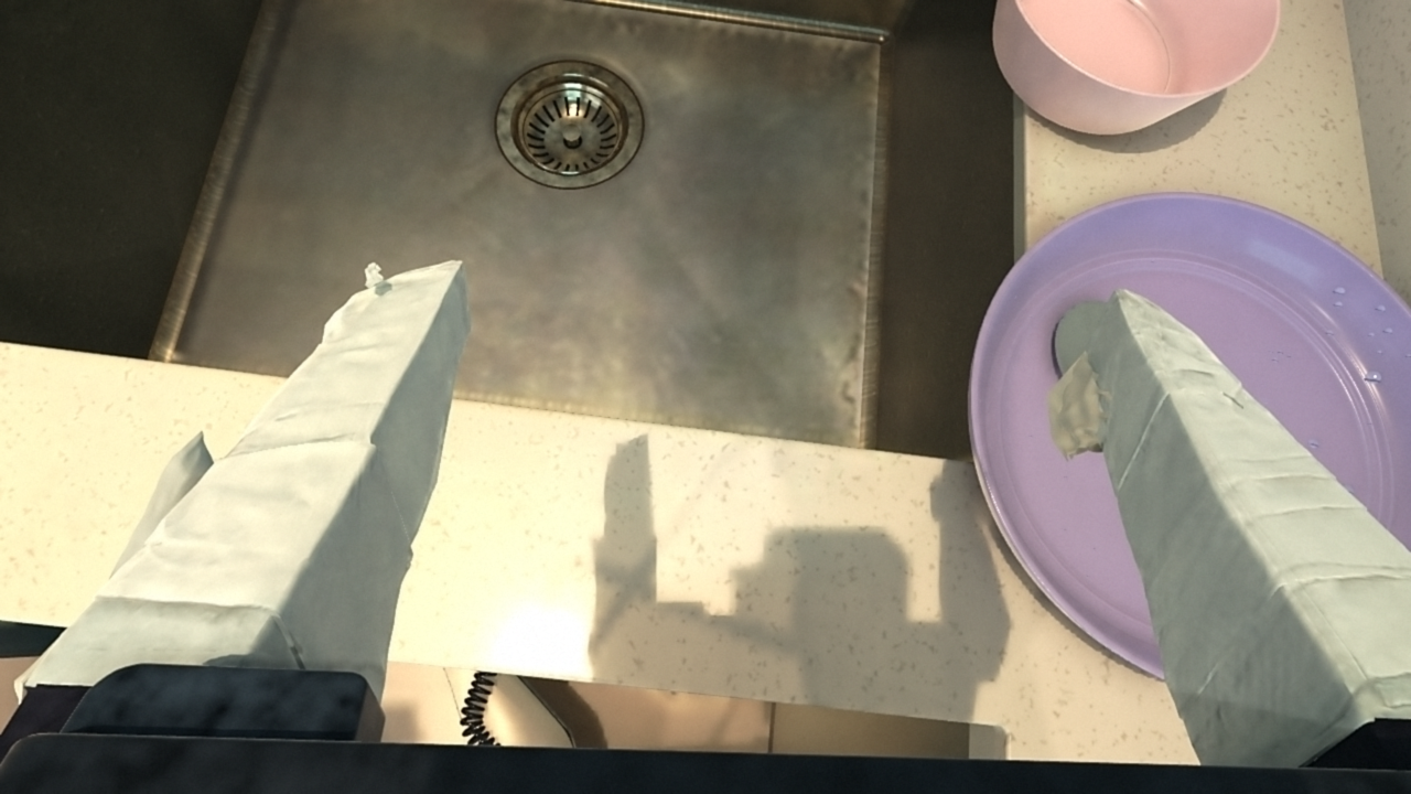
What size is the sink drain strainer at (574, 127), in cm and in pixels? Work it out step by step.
True size: about 7.9 cm
Endpoints: (517, 127), (622, 127)
Size in the image = 622 - 517 = 105 px
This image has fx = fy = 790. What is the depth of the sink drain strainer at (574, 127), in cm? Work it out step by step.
Distance from the camera = focal length * true size / size in the image = 790 * 7.9 / 105 = 59.4 cm
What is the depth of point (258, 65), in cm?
58.8
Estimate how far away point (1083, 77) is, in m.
0.319
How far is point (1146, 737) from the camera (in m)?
0.297
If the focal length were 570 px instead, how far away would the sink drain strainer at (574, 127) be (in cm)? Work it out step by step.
Distance from the camera = focal length * true size / size in the image = 570 * 7.9 / 105 = 42.9 cm
